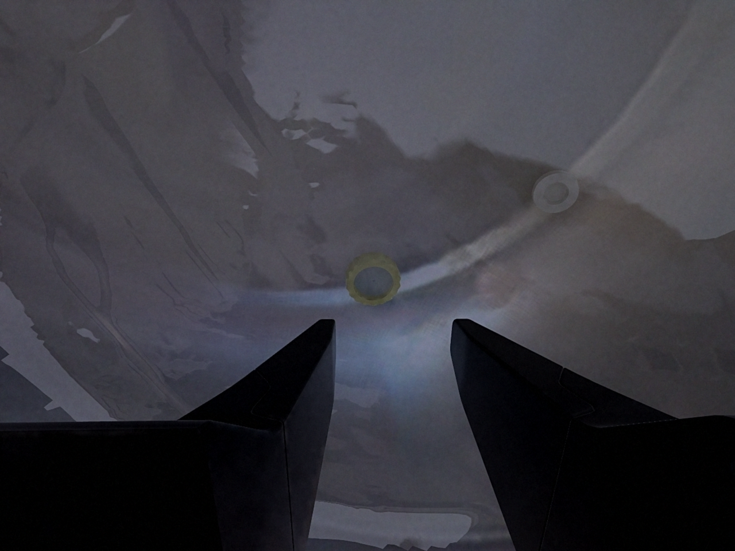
Q1. How do the surface at x=392, y=549 and the surface at x=317, y=352 compare, which is closer to the camera? Use a full sentence.
A1. Out of the surface at x=392, y=549 and the surface at x=317, y=352, closest to the camera is the surface at x=317, y=352.

Q2. What depth does the camera see the surface at x=504, y=457 at? Measure in cm. Roughly is fine. Use a full sentence.
A2. Looking through the camera, the surface at x=504, y=457 is about 8 cm away.

Q3. Could you work out the distance between the surface at x=260, y=394 and the surface at x=317, y=352? Measure in cm. Roughly is fine. Use a full sentence.
A3. As the crow flies, the surface at x=260, y=394 to the surface at x=317, y=352 is 2 cm.

Q4. Judging from the image, how far is the surface at x=504, y=457 from the surface at x=523, y=507? Measure in cm. Roughly is fine. Use a full sentence.
A4. The 3D distance between the surface at x=504, y=457 and the surface at x=523, y=507 comes to 1 cm.

Q5. How far is the surface at x=260, y=394 from me, looking through this camera? Measure in cm. Roughly is fine. Use a full sentence.
A5. The camera sees the surface at x=260, y=394 at a depth of 6 cm.

